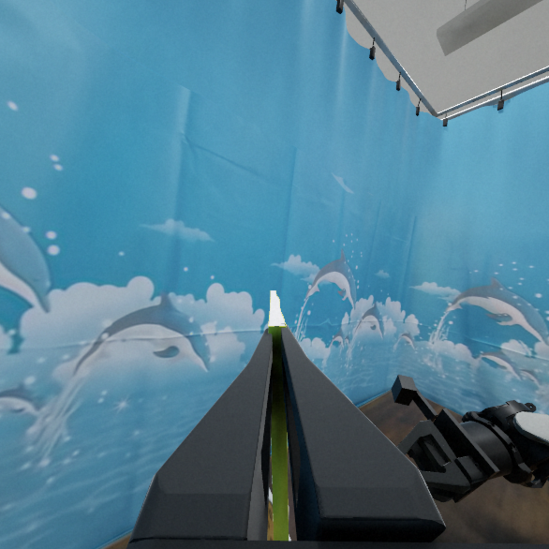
1. Point (x=277, y=452) vs point (x=534, y=417): is the first one farther from the camera?
no
2. How far away does point (x=426, y=407) sit from the point where this was shot? Tell me briefly.
About 33.9 cm.
3. Which of these two is further from the camera: point (x=546, y=462), point (x=276, y=451)? Answer in a sentence.
Point (x=546, y=462) is more distant.
4. distance camera point (x=324, y=528)
Answer in a sentence.
That's 3.4 cm.
5. If you stretched a string from point (x=276, y=451) straight to point (x=324, y=528), how long would it be? Tell me briefly.
roughly 8.3 cm
6. how far away is point (x=277, y=452) from point (x=546, y=462)
Answer in a sentence.
I get 41.9 cm.
7. depth of point (x=274, y=422)
Tell me briefly.
Around 10.3 cm.
8. From point (x=426, y=407), how far is point (x=274, y=422)? Tell me briefly.
Best guess: 36.1 cm.
